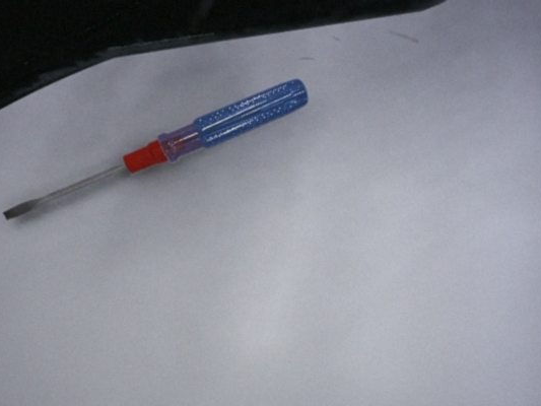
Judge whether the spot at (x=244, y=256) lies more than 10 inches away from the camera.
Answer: No.
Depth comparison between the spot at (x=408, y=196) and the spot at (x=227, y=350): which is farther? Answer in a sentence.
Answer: In terms of distance to the camera, between the spot at (x=408, y=196) and the spot at (x=227, y=350) the larger belongs to the spot at (x=408, y=196).
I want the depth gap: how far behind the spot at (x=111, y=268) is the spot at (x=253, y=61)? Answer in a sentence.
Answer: Along the optical axis, the spot at (x=253, y=61) is offset behind the spot at (x=111, y=268) by 1.1 inches.
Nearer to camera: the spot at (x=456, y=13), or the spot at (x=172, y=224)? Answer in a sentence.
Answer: Looking at the spot at (x=456, y=13) and the spot at (x=172, y=224), what sits nearer the lens is the spot at (x=172, y=224).
